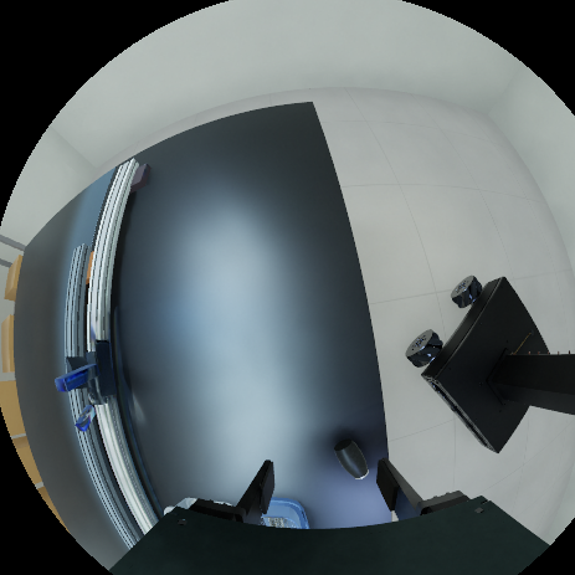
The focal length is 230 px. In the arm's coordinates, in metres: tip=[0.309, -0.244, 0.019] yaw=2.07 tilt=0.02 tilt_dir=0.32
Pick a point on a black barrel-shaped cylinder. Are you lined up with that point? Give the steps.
Black barrel-shaped cylinder: pixel (347, 451)
Spot straight below the gripper: (323, 434)
Gap right in the picture: about 0.024 m
Gap up in the picture: about -0.011 m
Picture right, in the arm's axes = (cos(yaw), sin(yaw)) = (cos(2.07), sin(2.07)) = (-0.479, 0.878)
Picture up, in the arm's axes = (-sin(yaw), cos(yaw)) = (-0.878, -0.479)
Move = gap right * picture right + gap up * picture up = 0.024 * (-0.479, 0.878) + (-0.011) * (-0.878, -0.479) = (-0.002, 0.026) m
Target = tip + move = (0.309, -0.244) + (-0.002, 0.026) = (0.307, -0.218) m
Distance to move = sqrt((-0.002)^2 + 0.026^2) = 0.026 m
Lined up (within 0.02 m)? 0.026 >= 0.02, so no
